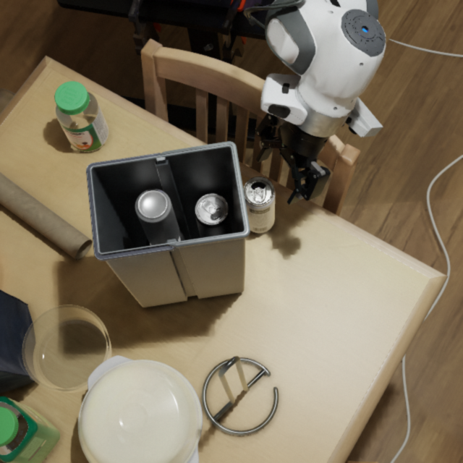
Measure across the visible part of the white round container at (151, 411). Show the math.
True size ≈ 19.3 cm
Edges: (79, 411), (200, 411)
Size in the image = 200 - 79 = 121 px
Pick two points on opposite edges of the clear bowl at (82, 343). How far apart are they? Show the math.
True size ≈ 14.9 cm
Edges: (38, 384), (92, 312)
Size in the image = √((92 - 38)² + (384 - 312)²) = 90 px
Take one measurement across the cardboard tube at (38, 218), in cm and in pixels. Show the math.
True size ≈ 4.6 cm
Edges: (32, 227), (47, 207)
Size in the image = √((47 - 32)² + (227 - 207)²) = 25 px
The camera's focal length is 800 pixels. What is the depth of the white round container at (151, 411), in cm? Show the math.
Distance = focal length · true size / size in the image = 800 · 19.3 / 121 = 127.6 cm
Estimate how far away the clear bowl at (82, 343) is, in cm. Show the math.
Distance = focal length · true size / size in the image = 800 · 14.9 / 90 = 132.4 cm
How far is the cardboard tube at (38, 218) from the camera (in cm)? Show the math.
Distance = focal length · true size / size in the image = 800 · 4.6 / 25 = 147.2 cm
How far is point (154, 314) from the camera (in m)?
1.451
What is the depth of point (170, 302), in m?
1.448
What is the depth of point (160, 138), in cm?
156.8
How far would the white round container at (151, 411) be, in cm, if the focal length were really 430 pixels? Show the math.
Distance = focal length · true size / size in the image = 430 · 19.3 / 121 = 68.6 cm
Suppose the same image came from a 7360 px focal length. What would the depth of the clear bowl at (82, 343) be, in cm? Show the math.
Distance = focal length · true size / size in the image = 7360 · 14.9 / 90 = 1218.5 cm
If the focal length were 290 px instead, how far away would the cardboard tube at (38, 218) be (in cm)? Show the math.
Distance = focal length · true size / size in the image = 290 · 4.6 / 25 = 53.4 cm
